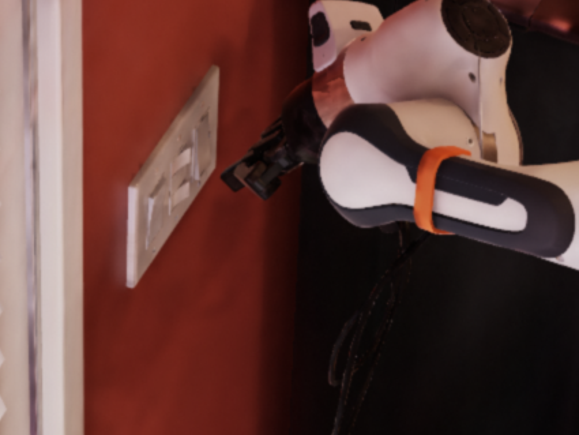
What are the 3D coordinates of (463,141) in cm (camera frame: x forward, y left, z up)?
(341.8, -14.2, 6.2)

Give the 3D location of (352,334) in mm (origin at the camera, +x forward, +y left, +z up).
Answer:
(4014, -60, -112)

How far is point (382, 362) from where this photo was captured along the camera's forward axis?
4021 mm

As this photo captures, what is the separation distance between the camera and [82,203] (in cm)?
340.8

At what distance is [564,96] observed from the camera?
3684 millimetres

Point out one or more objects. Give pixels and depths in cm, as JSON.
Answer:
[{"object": "light switch plate", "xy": [177, 134], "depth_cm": 361.0}]

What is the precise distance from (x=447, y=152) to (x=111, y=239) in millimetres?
363

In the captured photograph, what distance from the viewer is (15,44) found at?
3225 millimetres

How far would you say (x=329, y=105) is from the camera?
3.522 metres

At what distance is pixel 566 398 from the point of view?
3940 millimetres

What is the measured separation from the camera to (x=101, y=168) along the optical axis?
3.477 m

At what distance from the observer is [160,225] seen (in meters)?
3.644
